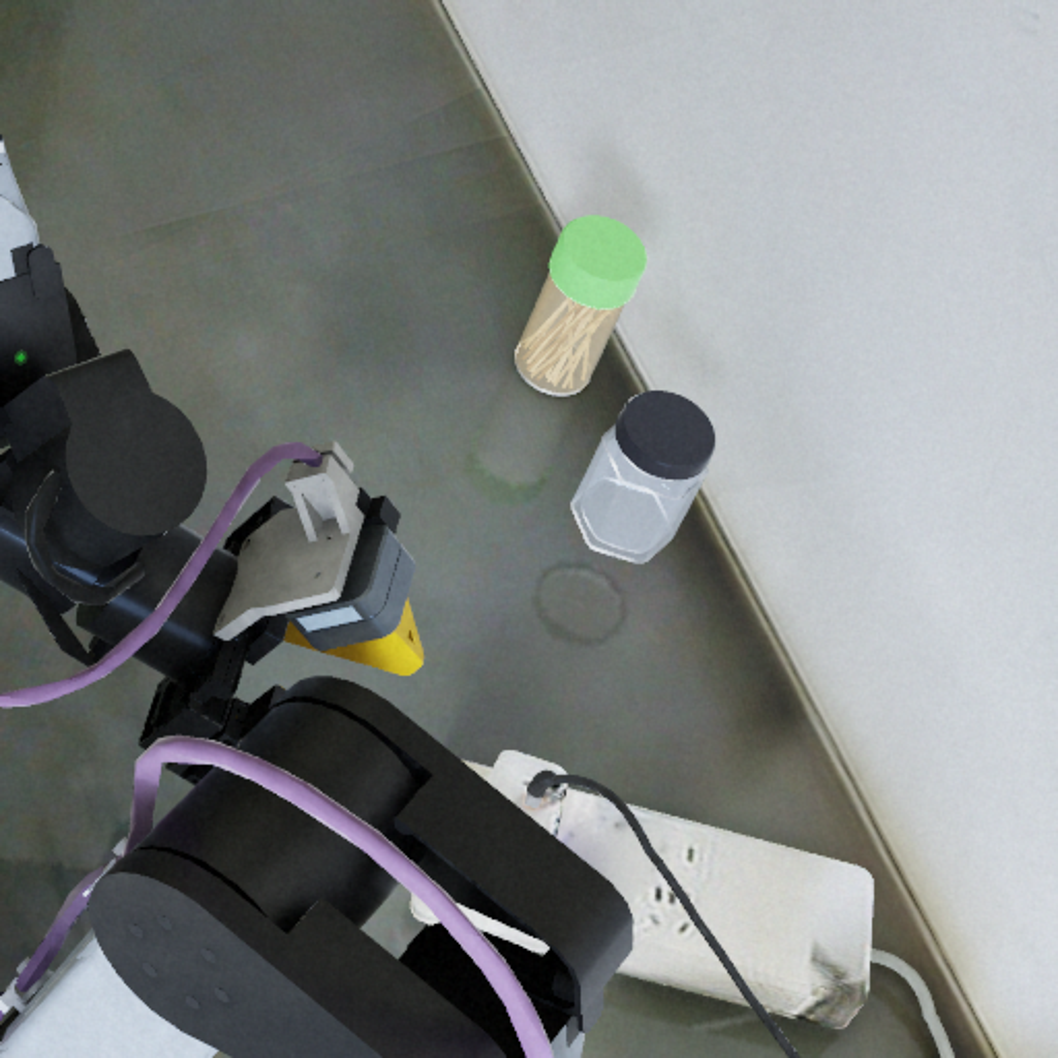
**Jaw opening for the green lid near x=600, y=246 in meters?**
0.04 m.

**I'm about to grab the jar lid near x=676, y=430. How wide is it in meters?**
0.05 m.

**Give an estimate of the distance between the empty clear jar near x=612, y=511 and the jar lid near x=676, y=430. [meters]**
0.05 m.

**Find the depth of the jar lid near x=676, y=430. [meters]**
1.37 m.

**Could you tell me how far apart the dark charging cable near x=751, y=997 and the power strip cord near x=943, y=1048 really are in meters?**
0.16 m.

